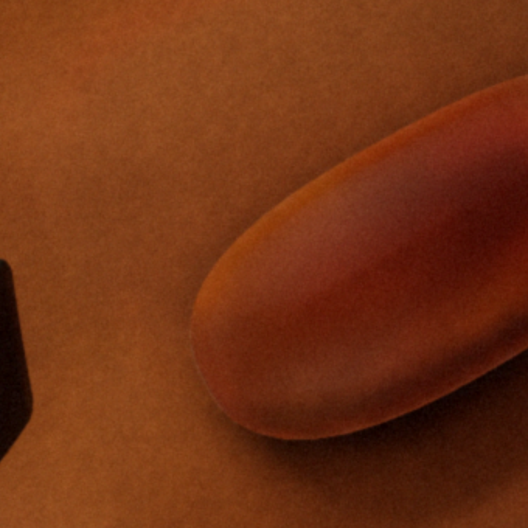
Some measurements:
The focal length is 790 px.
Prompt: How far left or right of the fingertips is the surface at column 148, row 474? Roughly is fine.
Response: Left by 3 centimetres.

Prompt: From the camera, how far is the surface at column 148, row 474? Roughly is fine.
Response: 13 centimetres.

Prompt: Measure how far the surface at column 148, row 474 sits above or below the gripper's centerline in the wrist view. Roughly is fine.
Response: Down by 4 centimetres.

